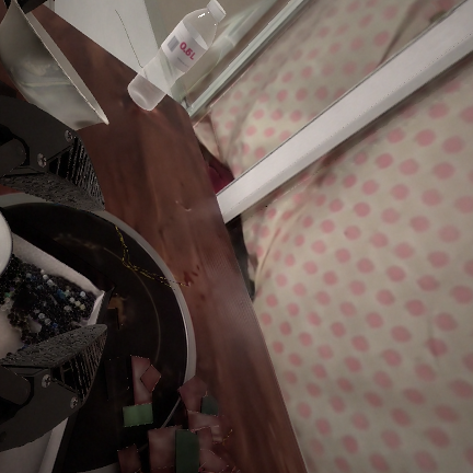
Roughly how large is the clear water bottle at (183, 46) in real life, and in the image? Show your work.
True size: about 20.5 cm
Edge pixels: (135, 103), (211, 15)
Size in pixels = sqrt((211 - 135)^2 + (103 - 15)^2) = 116 px
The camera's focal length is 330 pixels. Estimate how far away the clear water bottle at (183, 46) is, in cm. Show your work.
Distance = focal length * true size / size in pixels = 330 * 20.5 / 116 = 58.3 cm
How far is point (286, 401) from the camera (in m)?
0.65
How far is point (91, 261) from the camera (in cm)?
40.3
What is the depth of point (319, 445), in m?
0.60
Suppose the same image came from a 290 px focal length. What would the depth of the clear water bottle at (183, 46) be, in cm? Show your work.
Distance = focal length * true size / size in pixels = 290 * 20.5 / 116 = 51.2 cm
